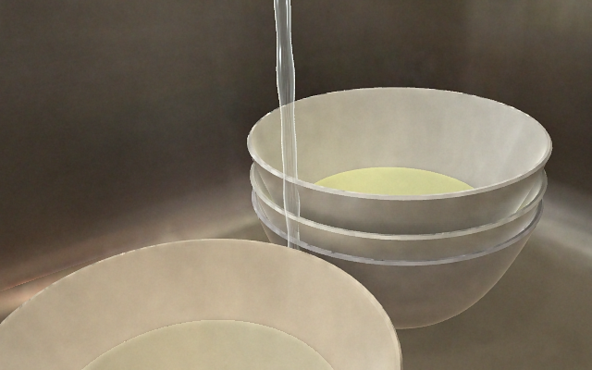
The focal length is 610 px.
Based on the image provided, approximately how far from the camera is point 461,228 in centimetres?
21.6

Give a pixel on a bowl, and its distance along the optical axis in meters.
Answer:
[388,241], 0.210 meters

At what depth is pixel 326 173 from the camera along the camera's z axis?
30.4 centimetres

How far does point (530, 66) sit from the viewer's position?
1.064 ft

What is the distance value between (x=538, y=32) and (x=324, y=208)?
17.5 centimetres

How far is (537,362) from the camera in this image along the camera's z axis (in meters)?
0.250

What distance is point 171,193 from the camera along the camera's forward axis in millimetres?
330

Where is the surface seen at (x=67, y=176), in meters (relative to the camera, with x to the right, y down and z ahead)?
(-0.110, -0.004, 0.296)

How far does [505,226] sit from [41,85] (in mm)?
209

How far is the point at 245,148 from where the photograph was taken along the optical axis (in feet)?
1.143

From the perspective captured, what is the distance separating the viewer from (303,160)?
0.297m

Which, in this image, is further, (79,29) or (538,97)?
(538,97)

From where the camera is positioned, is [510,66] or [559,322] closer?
[559,322]

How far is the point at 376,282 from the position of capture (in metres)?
0.222

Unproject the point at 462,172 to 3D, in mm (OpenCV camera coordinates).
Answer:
(80, -6, 295)

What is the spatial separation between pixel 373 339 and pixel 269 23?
203mm

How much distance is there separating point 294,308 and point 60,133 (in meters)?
0.146
